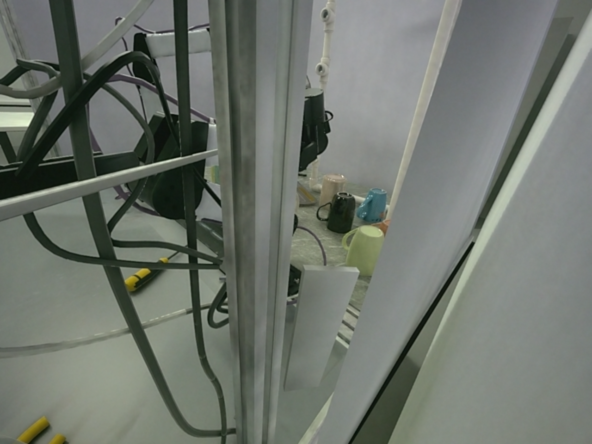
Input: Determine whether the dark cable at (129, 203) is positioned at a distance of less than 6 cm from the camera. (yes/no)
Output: No.
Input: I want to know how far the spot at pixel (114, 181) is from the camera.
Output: 6.9 cm.
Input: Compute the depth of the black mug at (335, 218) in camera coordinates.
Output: 75.5 cm.
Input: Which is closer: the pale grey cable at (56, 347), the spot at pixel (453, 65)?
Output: The spot at pixel (453, 65).
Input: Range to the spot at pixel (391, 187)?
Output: 112.0 cm.
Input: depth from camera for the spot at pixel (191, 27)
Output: 75.7 cm.
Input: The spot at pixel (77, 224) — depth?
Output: 68.7 cm.
